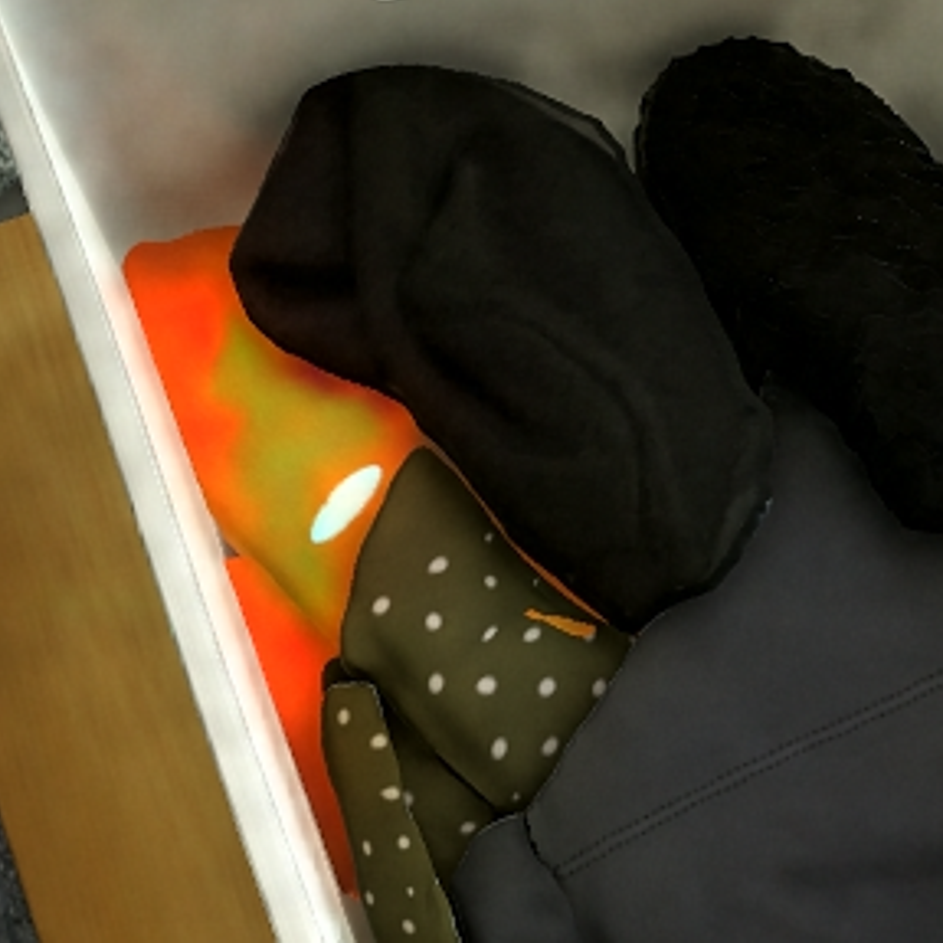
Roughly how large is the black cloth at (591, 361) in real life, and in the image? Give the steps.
True span ≈ 17.3 cm
Endpoints: (295, 113), (768, 510)
Apparent span = √((768 - 295)² + (510 - 113)²) = 618 px
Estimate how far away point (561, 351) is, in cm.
38.5
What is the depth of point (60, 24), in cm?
37.0
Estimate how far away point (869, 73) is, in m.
0.53
